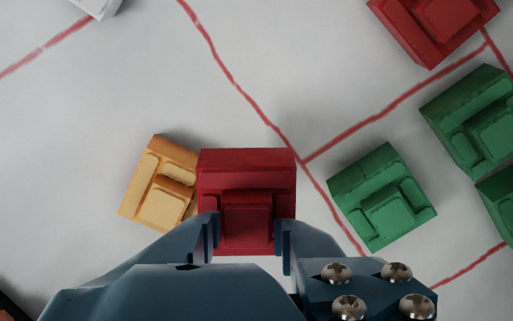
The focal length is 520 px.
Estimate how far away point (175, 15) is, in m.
0.21
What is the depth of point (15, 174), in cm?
22.8
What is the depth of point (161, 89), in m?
0.22
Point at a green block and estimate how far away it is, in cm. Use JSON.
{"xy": [481, 143], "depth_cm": 19.5}
